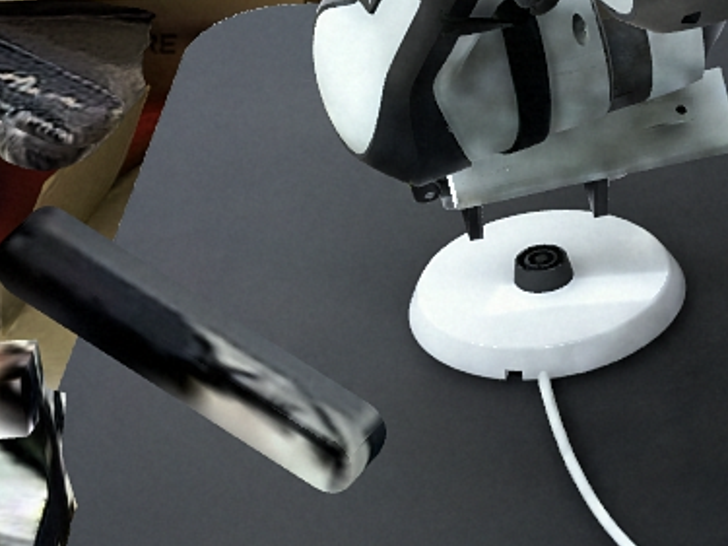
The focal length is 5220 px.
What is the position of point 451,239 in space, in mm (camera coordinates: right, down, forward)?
(44, -17, 2658)

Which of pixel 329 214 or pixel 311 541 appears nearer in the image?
pixel 311 541

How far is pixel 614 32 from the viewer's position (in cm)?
224.5

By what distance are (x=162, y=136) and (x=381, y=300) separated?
0.707 ft

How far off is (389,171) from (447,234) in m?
0.400

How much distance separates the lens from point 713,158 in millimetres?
2689

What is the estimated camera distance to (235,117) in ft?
9.143

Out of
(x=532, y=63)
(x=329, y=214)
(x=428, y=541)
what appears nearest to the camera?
(x=532, y=63)

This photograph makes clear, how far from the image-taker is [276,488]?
2497 mm

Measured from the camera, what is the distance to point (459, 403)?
253.6 centimetres

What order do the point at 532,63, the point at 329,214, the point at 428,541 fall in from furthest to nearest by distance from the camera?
the point at 329,214
the point at 428,541
the point at 532,63

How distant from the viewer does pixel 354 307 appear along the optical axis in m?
2.618

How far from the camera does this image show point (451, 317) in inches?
101.10

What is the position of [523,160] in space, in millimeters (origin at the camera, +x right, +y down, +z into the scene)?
(72, -51, 2368)

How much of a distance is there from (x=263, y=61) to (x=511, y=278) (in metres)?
0.297

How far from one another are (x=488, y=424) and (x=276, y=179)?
0.872 ft

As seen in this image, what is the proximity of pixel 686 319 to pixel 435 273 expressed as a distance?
0.130 metres

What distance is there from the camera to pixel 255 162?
2.747 m

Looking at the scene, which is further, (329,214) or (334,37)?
(329,214)

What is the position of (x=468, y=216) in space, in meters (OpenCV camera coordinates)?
(0.051, -0.027, 2.540)

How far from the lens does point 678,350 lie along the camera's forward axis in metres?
2.548

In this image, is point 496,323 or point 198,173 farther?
point 198,173

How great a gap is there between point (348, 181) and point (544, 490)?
308 millimetres
